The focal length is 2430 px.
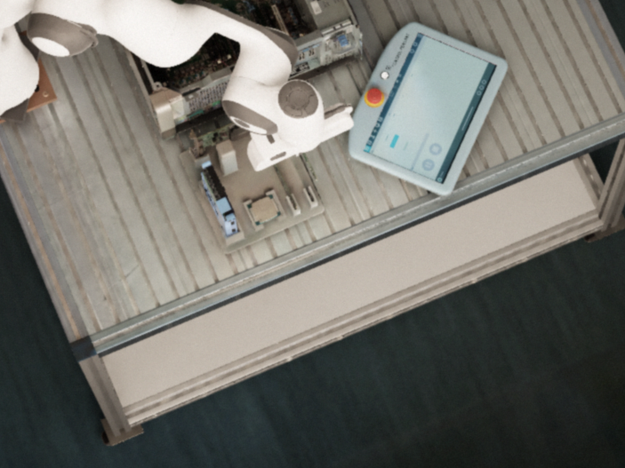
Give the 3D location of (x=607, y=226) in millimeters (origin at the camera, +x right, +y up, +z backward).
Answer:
(653, 18, -5379)

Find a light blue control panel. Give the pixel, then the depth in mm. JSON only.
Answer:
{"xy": [409, 118], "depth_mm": 4633}

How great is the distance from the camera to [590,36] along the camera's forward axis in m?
4.71

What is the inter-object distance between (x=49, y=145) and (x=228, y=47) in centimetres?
39.4

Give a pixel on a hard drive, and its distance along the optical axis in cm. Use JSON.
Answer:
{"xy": [208, 180], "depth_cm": 448.2}

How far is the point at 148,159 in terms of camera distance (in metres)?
4.66

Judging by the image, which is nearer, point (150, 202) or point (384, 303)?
point (150, 202)

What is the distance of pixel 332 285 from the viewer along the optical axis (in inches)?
208.24

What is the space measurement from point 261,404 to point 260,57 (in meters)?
1.31

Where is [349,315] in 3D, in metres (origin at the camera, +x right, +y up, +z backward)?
(0.081, -0.177, -5.270)

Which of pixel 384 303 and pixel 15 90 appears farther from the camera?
pixel 384 303

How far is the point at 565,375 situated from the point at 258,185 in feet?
3.54

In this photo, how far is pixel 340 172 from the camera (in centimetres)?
464.5

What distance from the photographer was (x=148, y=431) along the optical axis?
5361mm

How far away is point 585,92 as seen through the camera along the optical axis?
15.360 feet

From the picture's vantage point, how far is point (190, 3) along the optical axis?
416.9 cm

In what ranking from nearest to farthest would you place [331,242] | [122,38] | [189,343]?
[122,38] → [331,242] → [189,343]

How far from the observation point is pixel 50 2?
159.17 inches

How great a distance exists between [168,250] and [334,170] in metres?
0.35

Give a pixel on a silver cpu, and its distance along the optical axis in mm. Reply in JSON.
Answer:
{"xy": [265, 205], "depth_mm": 4607}
